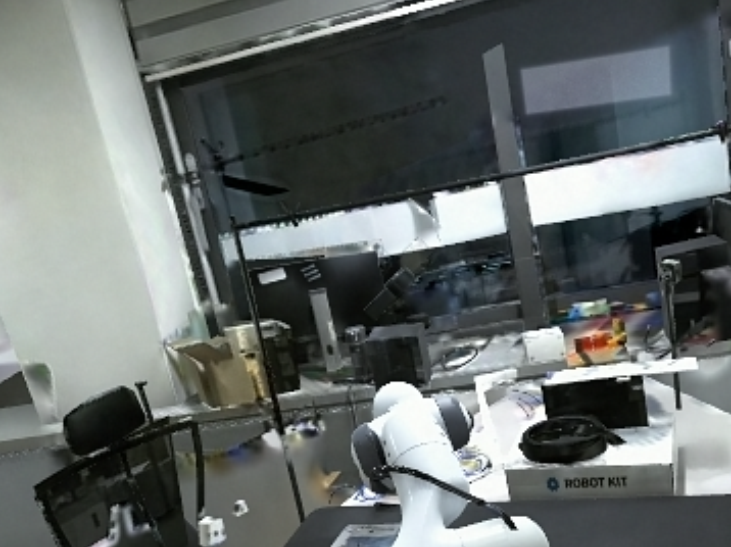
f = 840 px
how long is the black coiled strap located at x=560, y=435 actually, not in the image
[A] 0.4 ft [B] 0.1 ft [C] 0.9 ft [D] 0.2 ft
C
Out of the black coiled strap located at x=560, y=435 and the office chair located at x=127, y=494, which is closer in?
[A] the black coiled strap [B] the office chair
A
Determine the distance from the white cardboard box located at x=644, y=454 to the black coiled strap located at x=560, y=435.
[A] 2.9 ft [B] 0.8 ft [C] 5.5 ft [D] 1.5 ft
B
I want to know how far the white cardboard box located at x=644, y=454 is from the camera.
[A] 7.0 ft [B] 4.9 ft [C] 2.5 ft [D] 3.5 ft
A
